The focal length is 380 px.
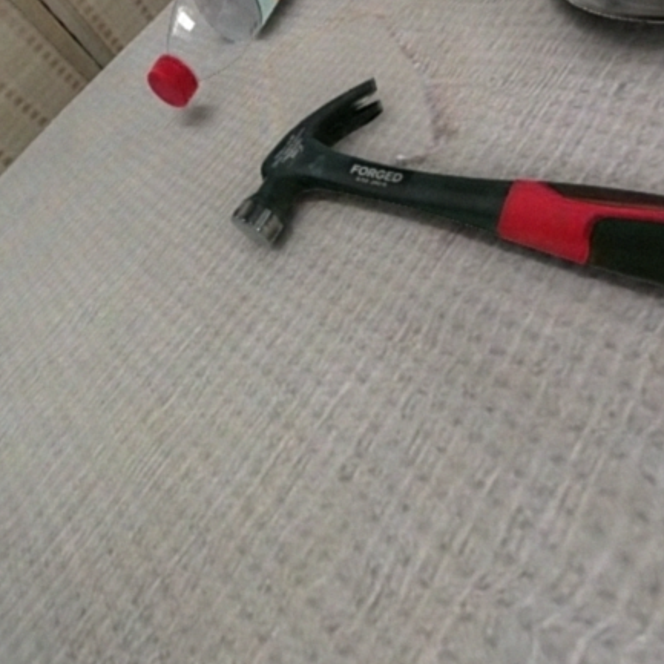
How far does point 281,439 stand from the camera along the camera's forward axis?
0.17 metres

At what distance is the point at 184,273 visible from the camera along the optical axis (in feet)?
0.74

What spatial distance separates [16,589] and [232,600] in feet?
0.38

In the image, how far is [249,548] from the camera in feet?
0.54

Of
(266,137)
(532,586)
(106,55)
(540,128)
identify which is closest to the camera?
(532,586)

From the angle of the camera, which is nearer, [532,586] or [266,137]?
[532,586]

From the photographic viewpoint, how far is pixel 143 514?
0.604 ft

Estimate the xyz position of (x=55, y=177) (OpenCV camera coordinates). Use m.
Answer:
(-0.254, -0.146, 0.322)

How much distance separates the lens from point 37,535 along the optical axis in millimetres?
200

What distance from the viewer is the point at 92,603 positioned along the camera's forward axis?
0.18 metres

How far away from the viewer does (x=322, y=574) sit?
6.01 inches

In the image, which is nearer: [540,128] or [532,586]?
[532,586]

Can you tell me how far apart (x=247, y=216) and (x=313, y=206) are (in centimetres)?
4.1

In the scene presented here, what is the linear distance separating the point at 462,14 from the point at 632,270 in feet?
0.67

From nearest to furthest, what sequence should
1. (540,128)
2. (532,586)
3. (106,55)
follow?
(532,586)
(540,128)
(106,55)

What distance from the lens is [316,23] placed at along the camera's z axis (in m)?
0.27

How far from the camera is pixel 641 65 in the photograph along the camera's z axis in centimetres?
17.0

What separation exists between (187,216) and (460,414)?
20.4 cm

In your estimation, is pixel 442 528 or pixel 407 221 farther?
pixel 407 221

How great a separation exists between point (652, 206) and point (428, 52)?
0.555 feet

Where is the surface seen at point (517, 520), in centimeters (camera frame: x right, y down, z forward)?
(6.0, 5.9, 13.8)

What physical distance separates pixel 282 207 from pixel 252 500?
5.57 inches

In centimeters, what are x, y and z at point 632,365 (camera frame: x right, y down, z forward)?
(10.4, 0.9, 13.9)
